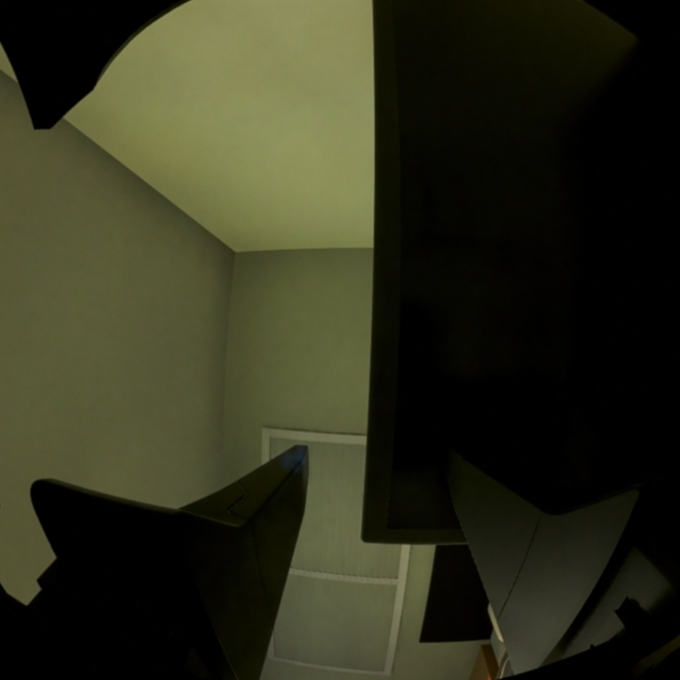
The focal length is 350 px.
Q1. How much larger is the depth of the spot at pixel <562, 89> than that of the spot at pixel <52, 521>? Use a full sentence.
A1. Behind the spot at pixel <52, 521>, at a greater camera distance, sits the spot at pixel <562, 89>, by 65 mm.

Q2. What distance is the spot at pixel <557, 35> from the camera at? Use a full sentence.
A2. From the lens, the spot at pixel <557, 35> is about 97 mm away.

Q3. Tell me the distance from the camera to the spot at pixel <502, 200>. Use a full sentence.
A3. Relative to the camera, the spot at pixel <502, 200> sits at a depth of 104 mm.

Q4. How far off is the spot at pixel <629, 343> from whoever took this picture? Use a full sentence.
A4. Seen from the camera, the spot at pixel <629, 343> lies at a depth of 98 mm.

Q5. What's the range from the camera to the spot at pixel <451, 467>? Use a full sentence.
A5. The z-distance from the camera to the spot at pixel <451, 467> is 99 mm.

